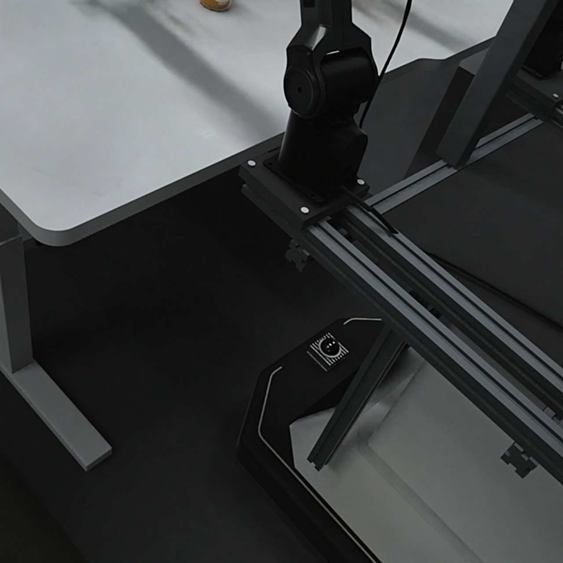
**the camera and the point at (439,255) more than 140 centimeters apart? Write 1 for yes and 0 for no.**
0

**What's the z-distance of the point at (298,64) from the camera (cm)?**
69.4 centimeters

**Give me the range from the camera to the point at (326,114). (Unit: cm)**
72.9 centimeters

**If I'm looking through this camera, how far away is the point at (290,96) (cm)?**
72.3 centimeters

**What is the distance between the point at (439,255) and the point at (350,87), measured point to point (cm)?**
24.2 centimeters

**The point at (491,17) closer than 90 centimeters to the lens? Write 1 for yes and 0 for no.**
0

